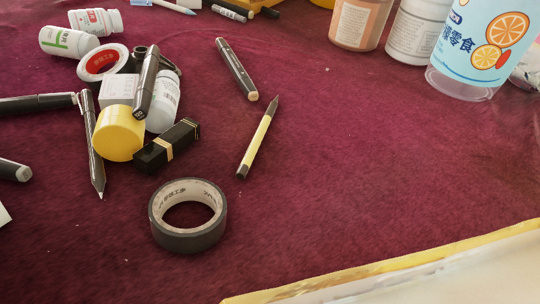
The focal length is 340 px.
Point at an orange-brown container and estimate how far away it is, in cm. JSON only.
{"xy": [360, 18], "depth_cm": 49.9}
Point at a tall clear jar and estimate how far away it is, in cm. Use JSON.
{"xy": [486, 19], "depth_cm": 38.9}
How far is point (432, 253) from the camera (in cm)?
23.1
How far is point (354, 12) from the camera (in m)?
0.496
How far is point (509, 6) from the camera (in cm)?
37.1
